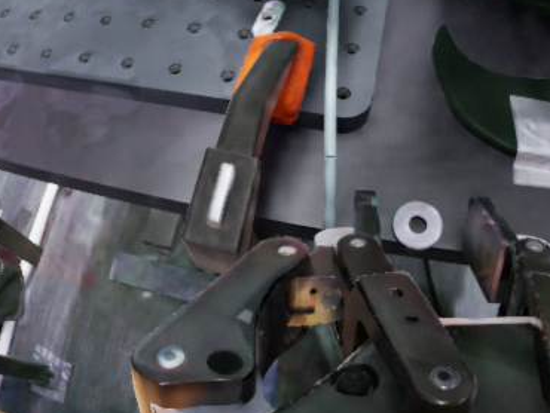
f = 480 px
The span of the washer at [402, 238] from edge to edge is 0.021m.
The distance from the washer at [402, 238] to the small oblong metal plate at [257, 28] is 0.113m.
The camera is separated from the washer at [402, 238] by 0.178m.
